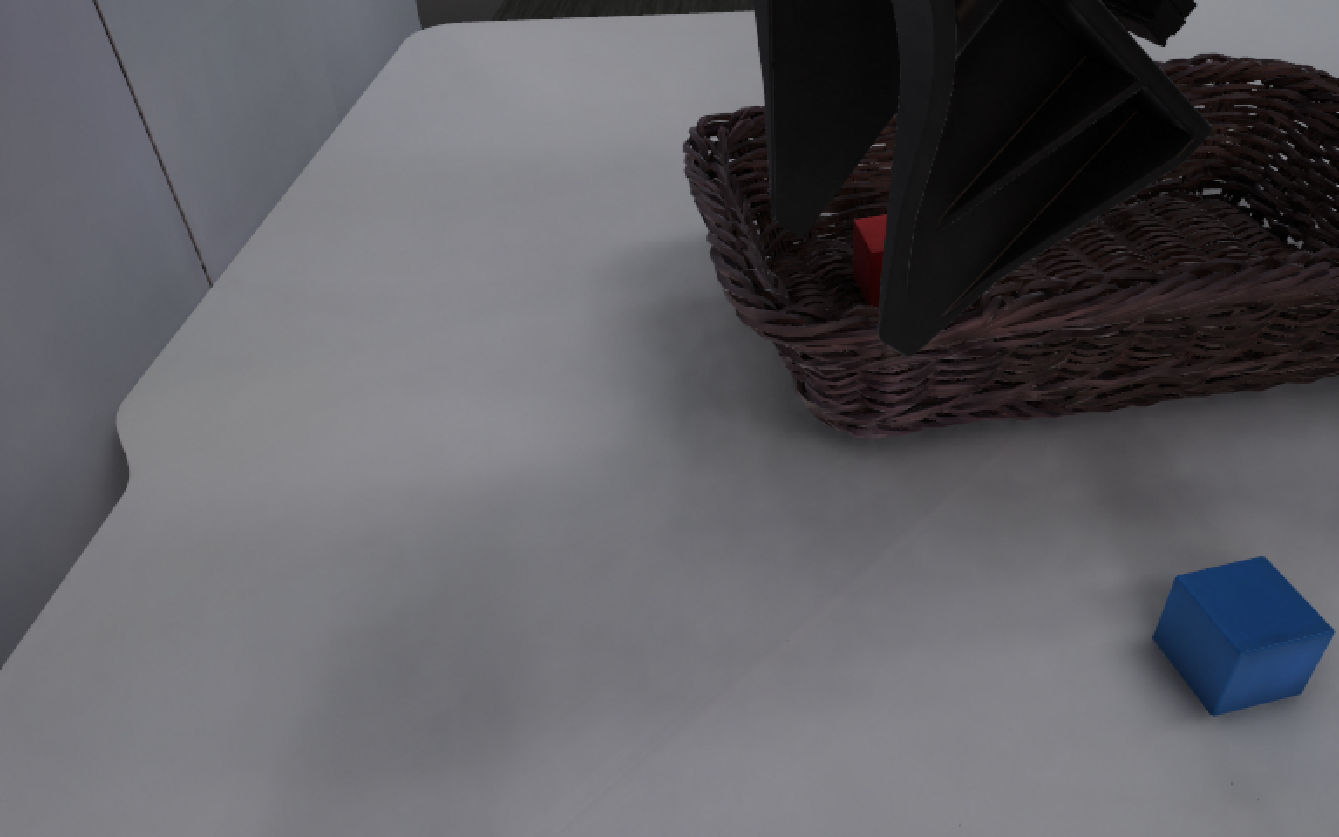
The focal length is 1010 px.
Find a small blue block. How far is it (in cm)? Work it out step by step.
Position in the image: (1235, 625)
Edges: (1181, 575), (1294, 695)
Apparent size = √((1294 - 1181)² + (695 - 575)²) = 165 px
Physical size ≈ 4.6 cm
Distance = focal length · physical size / apparent size = 1010 · 4.6 / 165 = 28.2 cm
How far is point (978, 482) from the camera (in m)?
0.366
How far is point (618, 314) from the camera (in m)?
0.465
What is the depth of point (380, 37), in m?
0.745
